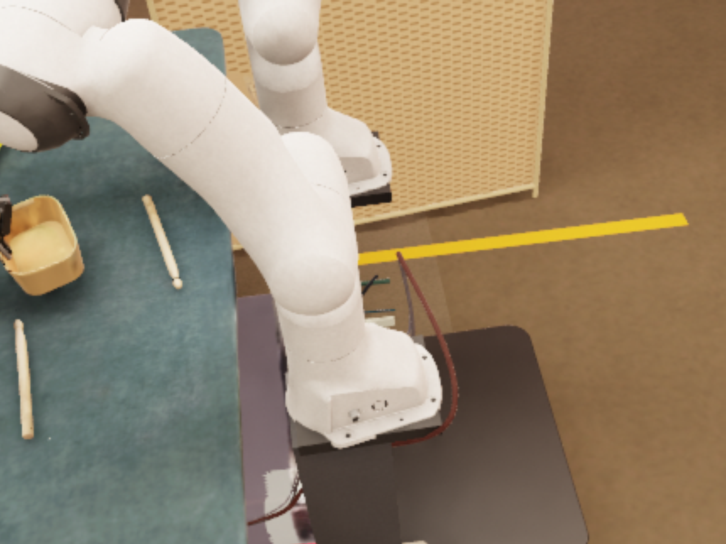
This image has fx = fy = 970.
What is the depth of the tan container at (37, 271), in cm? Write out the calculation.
Actual size ≈ 12.0 cm
Edge pixels: (2, 260), (72, 230)
Apparent size = √((72 − 2)² + (260 − 230)²) = 76 px
Distance from the camera = focal length × actual size / apparent size = 970 × 12.0 / 76 = 153.2 cm
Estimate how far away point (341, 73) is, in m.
2.29
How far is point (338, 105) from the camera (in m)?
2.36
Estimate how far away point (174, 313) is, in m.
1.54
